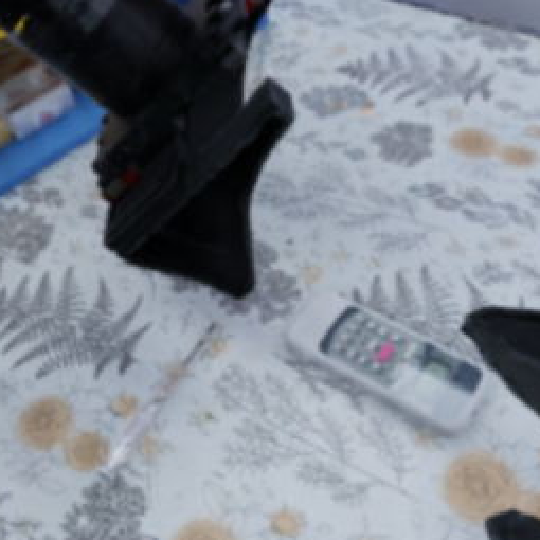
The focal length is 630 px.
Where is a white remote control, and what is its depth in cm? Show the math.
Pixel: (365, 354)
Edges: (299, 311), (476, 409)
Size in the image = √((476 − 299)² + (409 − 311)²) = 202 px
Actual size ≈ 13.4 cm
Distance = focal length × actual size / size in the image = 630 × 13.4 / 202 = 41.8 cm
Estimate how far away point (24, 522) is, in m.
0.401
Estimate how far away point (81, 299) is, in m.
0.506
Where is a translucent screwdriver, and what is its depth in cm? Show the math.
Pixel: (136, 433)
Edges: (101, 478), (215, 322)
Size in the image = √((215 − 101)² + (478 − 322)²) = 193 px
Actual size ≈ 13.4 cm
Distance = focal length × actual size / size in the image = 630 × 13.4 / 193 = 43.7 cm
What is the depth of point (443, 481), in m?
0.387
